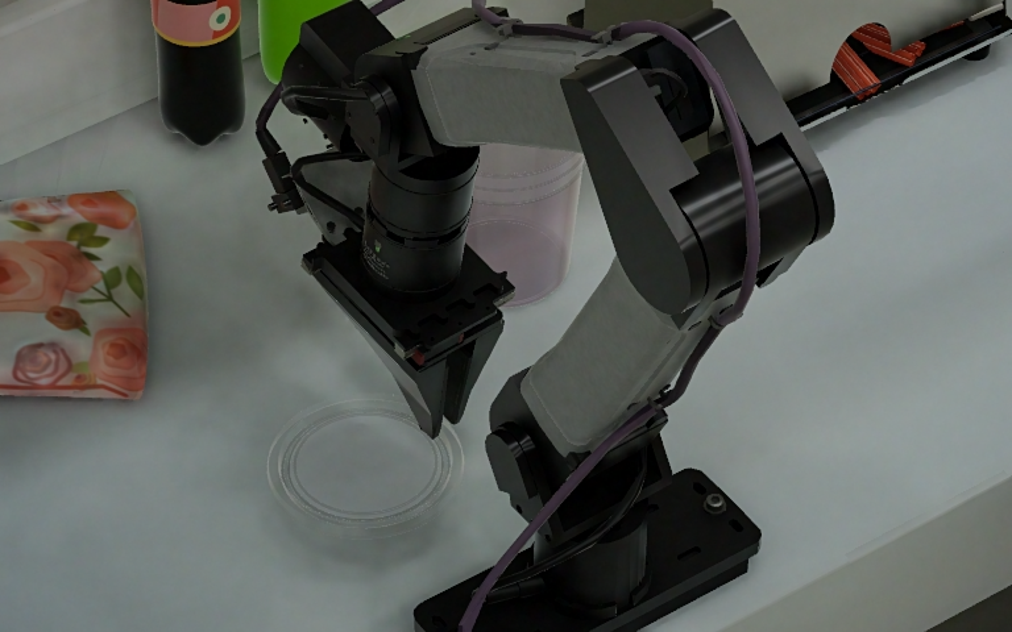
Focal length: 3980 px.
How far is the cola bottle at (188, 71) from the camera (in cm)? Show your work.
Physical size ≈ 5.4 cm
Opposite edges: (158, 74), (243, 68)
Size in the image = √((243 − 158)² + (74 − 68)²) = 85 px
Depth = focal length × physical size / size in the image = 3980 × 5.4 / 85 = 252.8 cm
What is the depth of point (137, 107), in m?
2.55
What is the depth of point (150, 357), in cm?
239.0
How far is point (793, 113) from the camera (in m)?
2.52
